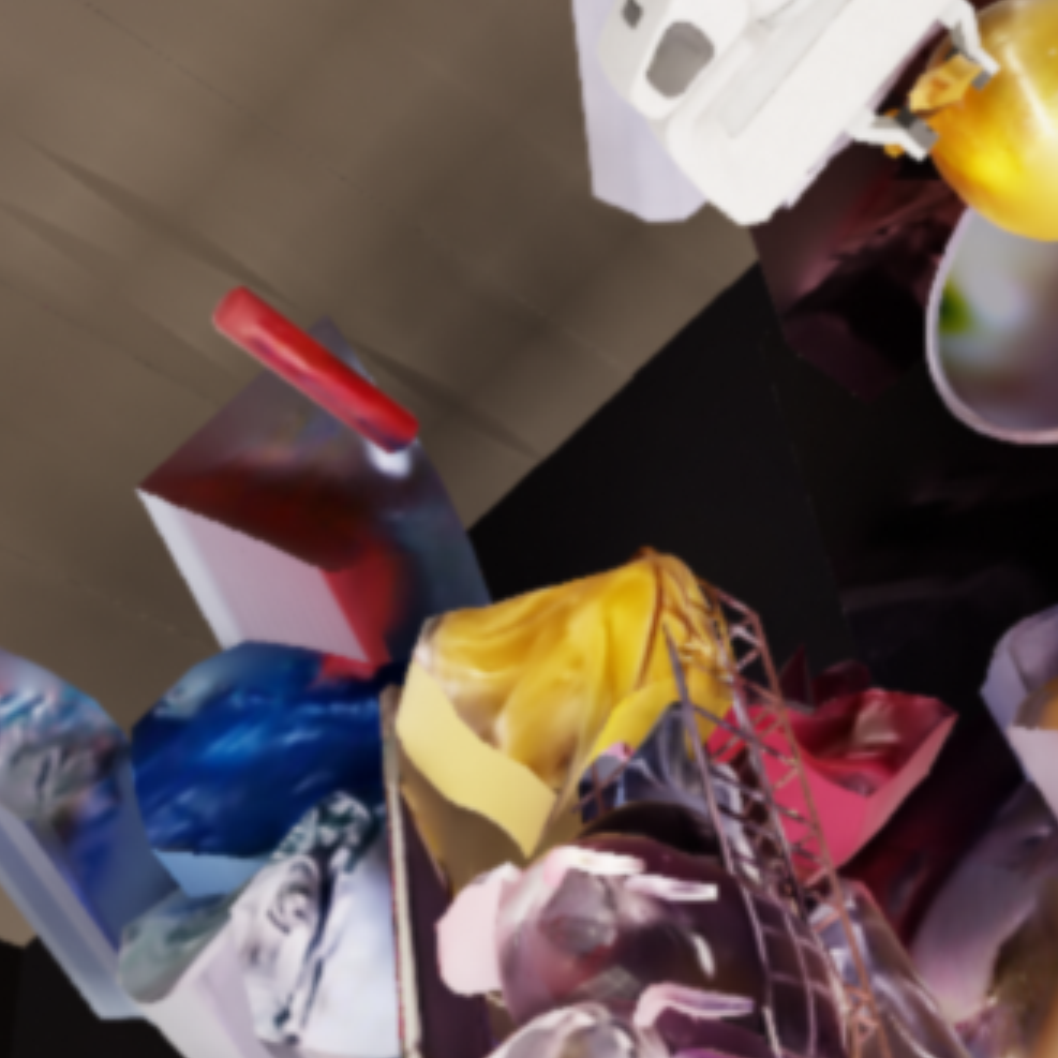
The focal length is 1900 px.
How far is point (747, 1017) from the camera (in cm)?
85.2
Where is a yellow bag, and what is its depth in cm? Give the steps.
Position in the image: (503, 686)
Endpoints: (431, 784), (658, 556)
Size in the image = √((658 - 431)² + (784 - 556)²) = 322 px
Real size ≈ 18.2 cm
Distance = focal length · real size / size in the image = 1900 · 18.2 / 322 = 107.4 cm
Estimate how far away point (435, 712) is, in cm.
107.4
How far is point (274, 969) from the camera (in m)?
2.49
